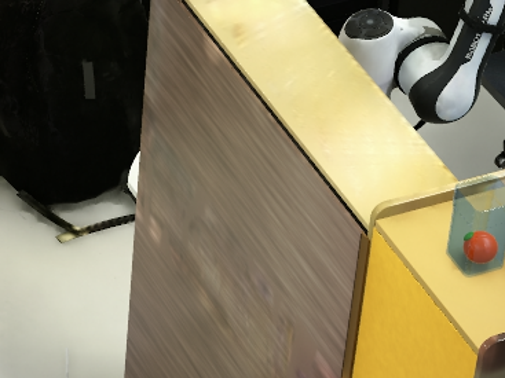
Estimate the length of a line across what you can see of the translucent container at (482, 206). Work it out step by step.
Actual span ≈ 12.5 cm
Opposite edges: (474, 276), (488, 174)
Span in pixels = √((488 - 474)² + (276 - 174)²) = 103 px
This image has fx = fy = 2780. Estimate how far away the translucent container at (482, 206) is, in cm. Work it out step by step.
Distance = focal length · actual span / span in pixels = 2780 · 12.5 / 103 = 337.4 cm
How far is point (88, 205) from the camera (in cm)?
500.8
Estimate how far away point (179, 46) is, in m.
3.866
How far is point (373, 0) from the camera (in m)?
5.242
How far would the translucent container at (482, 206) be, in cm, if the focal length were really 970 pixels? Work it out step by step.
Distance = focal length · actual span / span in pixels = 970 · 12.5 / 103 = 117.7 cm
